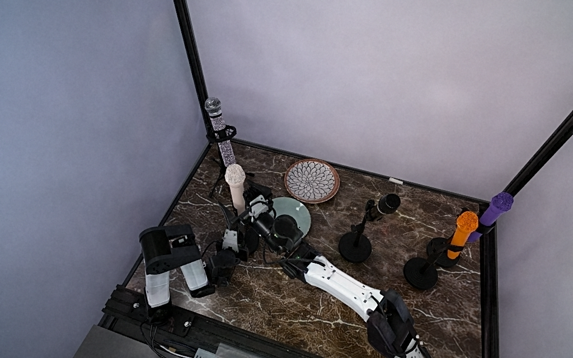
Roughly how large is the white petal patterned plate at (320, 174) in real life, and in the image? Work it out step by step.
Physical span ≈ 21.7 cm
Opposite edges: (284, 181), (339, 181)
Apparent span = 339 − 284 = 55 px
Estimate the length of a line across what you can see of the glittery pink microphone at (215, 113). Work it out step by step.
Physical span ≈ 10.3 cm
Opposite edges: (209, 97), (222, 129)
Apparent span = √((222 − 209)² + (129 − 97)²) = 35 px
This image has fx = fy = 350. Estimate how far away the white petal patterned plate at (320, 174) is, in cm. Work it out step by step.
Distance from the camera = focal length × physical span ÷ apparent span = 350 × 21.7 ÷ 55 = 138.1 cm
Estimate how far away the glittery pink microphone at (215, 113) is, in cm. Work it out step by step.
Distance from the camera = focal length × physical span ÷ apparent span = 350 × 10.3 ÷ 35 = 103.0 cm
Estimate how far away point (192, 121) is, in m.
1.388
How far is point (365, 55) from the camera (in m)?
1.060
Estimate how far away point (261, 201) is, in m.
0.829
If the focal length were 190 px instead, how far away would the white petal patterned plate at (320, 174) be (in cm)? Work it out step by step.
Distance from the camera = focal length × physical span ÷ apparent span = 190 × 21.7 ÷ 55 = 75.0 cm
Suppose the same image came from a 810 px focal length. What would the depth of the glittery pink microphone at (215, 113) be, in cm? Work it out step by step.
Distance from the camera = focal length × physical span ÷ apparent span = 810 × 10.3 ÷ 35 = 238.4 cm
